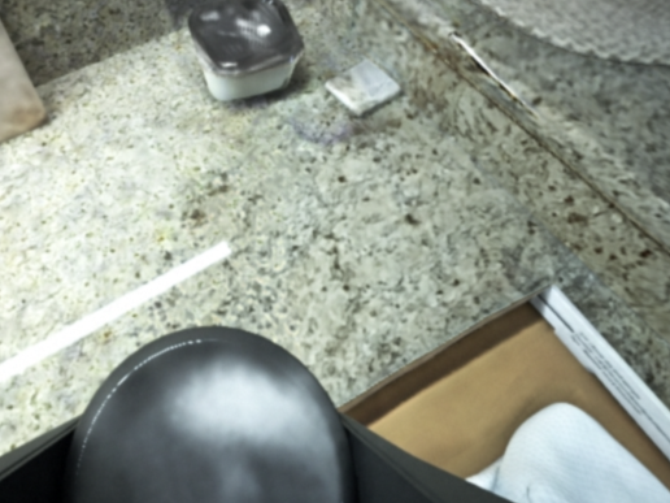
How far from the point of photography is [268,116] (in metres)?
0.535

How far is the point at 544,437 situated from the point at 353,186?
29.2 cm

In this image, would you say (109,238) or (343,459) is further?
(109,238)

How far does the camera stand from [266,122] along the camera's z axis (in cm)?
53.1

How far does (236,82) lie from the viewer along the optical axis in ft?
1.625

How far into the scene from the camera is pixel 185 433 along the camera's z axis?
0.094 metres

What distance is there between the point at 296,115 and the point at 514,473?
42.9cm

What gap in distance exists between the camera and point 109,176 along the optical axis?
0.449 m

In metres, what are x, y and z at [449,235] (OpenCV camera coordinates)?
(0.119, -0.023, 0.526)

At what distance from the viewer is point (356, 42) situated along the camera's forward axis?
2.006ft

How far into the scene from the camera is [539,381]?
18.94 inches

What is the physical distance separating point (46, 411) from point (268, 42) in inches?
18.92

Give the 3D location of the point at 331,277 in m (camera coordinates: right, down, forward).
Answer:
(-0.012, 0.025, 0.471)

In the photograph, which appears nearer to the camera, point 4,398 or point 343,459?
point 343,459

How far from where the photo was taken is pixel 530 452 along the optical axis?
41.4 centimetres

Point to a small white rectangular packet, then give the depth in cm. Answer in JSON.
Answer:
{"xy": [361, 94], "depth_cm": 56.8}

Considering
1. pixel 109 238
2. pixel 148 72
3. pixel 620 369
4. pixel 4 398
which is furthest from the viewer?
pixel 148 72

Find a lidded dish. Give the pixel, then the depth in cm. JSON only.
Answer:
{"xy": [261, 53], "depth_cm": 49.0}

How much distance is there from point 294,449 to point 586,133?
465 millimetres
